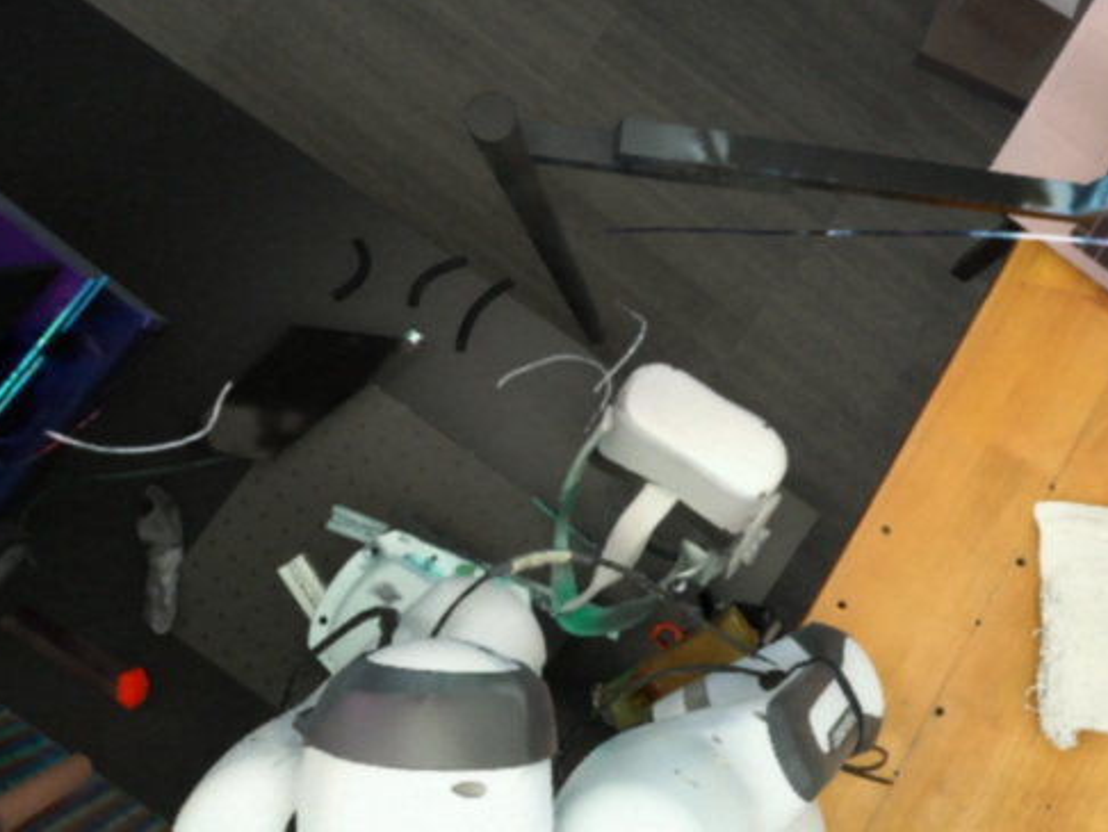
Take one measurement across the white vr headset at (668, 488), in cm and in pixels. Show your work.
Real size ≈ 17.4 cm
Edges: (588, 439), (753, 540)
Apparent size = √((753 - 588)² + (540 - 439)²) = 193 px
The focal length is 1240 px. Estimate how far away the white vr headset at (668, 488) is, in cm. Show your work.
Depth = focal length · real size / apparent size = 1240 · 17.4 / 193 = 111.8 cm
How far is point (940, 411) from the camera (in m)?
1.193
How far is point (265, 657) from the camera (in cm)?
122.7
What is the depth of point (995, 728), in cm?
116.3
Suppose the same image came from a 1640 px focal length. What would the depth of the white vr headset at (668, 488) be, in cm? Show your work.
Depth = focal length · real size / apparent size = 1640 · 17.4 / 193 = 147.9 cm
